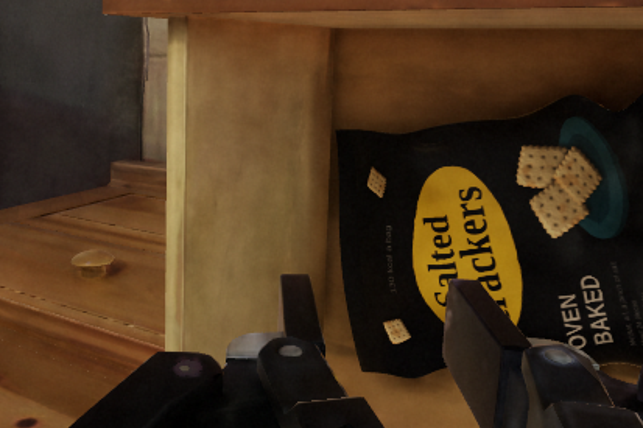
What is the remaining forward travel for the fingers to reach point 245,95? 5.7in
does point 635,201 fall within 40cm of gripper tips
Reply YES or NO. YES
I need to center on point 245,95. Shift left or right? left
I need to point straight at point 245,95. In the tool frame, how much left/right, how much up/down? 1.4in to the left; 1.4in up
